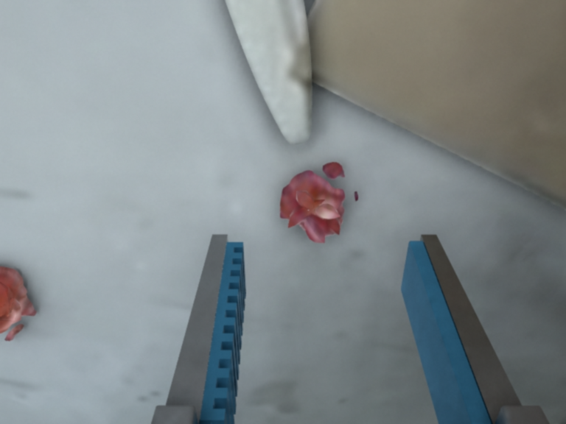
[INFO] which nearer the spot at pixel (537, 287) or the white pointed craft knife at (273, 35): white pointed craft knife at (273, 35)
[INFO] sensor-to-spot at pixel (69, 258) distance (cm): 16.5
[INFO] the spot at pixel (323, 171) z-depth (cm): 14.4
